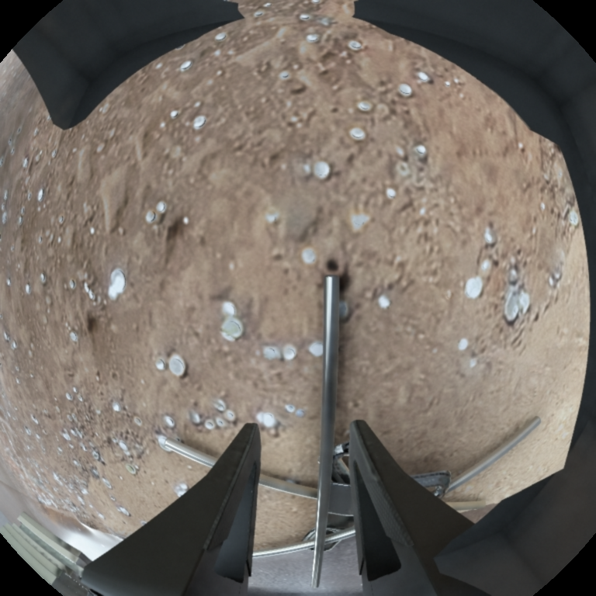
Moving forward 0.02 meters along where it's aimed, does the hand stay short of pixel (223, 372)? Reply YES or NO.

YES

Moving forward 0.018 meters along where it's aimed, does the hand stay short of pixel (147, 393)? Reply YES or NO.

YES

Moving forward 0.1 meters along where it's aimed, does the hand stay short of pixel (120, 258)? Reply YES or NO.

NO

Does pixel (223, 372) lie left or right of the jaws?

left

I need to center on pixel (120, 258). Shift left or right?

left

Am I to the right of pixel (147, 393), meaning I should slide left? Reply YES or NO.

YES

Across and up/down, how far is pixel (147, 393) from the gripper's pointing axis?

0.102 meters to the left and 0.030 meters down

